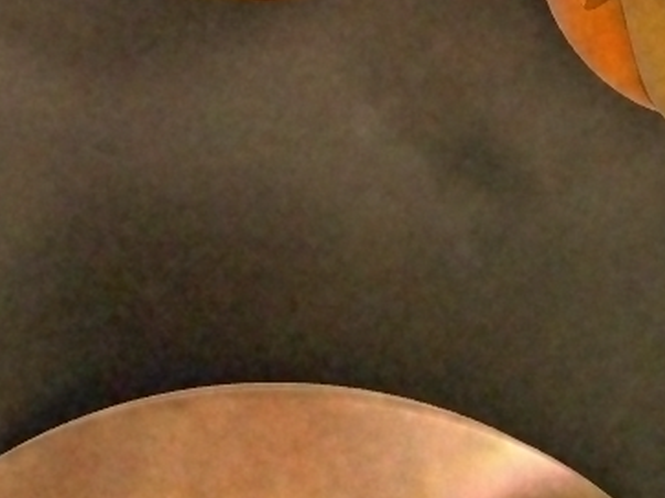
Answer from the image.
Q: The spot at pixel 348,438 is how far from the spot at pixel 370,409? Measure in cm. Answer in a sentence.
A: The distance from the spot at pixel 370,409 to the spot at pixel 348,438 is 0.5 cm.
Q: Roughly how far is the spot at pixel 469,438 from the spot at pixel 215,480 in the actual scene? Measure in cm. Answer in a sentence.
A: The distance separating the spot at pixel 469,438 and the spot at pixel 215,480 is roughly 2.6 cm.
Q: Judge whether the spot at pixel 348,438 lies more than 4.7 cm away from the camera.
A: yes
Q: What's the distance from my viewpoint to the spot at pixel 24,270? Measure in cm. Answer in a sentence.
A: Judging by eye, the spot at pixel 24,270 is 12.6 cm from the camera.
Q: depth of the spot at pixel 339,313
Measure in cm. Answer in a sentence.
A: The spot at pixel 339,313 sits 13.1 cm from the camera.
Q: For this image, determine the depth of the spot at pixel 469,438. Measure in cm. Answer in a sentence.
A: The camera sees the spot at pixel 469,438 at a depth of 11.8 cm.
